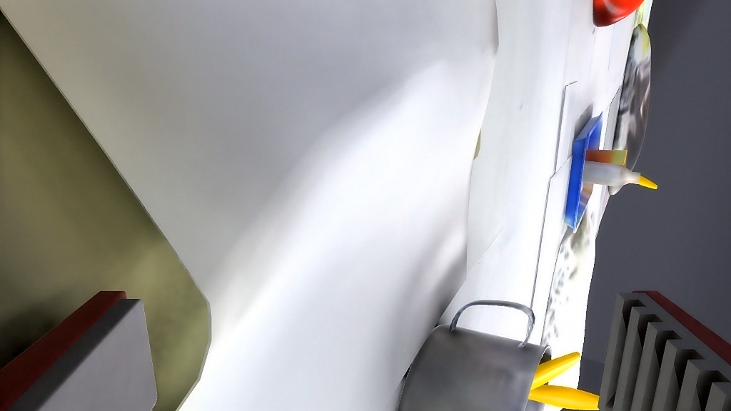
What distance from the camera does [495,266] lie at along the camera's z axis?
0.58m

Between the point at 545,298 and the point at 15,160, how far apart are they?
3.375 feet

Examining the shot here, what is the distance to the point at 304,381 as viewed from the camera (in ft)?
0.79

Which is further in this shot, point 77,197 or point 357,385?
point 357,385

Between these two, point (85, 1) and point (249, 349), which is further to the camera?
point (249, 349)

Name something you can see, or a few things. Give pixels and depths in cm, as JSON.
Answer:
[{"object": "white bottle", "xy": [608, 170], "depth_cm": 101.6}, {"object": "yellow handled brush", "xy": [559, 365], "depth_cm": 41.1}, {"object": "blue tray", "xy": [593, 135], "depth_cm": 116.0}, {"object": "white card", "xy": [565, 143], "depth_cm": 86.8}]

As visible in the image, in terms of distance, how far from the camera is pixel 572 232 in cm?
108.3

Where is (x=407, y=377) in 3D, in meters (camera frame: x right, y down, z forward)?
(0.033, 0.136, 0.379)

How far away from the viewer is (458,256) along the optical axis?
0.43m

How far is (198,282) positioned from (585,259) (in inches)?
46.16

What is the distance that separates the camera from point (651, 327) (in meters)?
0.06

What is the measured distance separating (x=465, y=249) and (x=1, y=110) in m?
0.40

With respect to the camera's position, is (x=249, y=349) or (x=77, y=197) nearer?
(x=77, y=197)

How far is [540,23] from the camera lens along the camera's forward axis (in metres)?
0.57

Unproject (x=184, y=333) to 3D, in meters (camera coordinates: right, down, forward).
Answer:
(-0.048, 0.034, 0.128)

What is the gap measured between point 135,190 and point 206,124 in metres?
0.03

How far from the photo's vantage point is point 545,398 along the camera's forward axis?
16.82 inches

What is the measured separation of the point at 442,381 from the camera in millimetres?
365
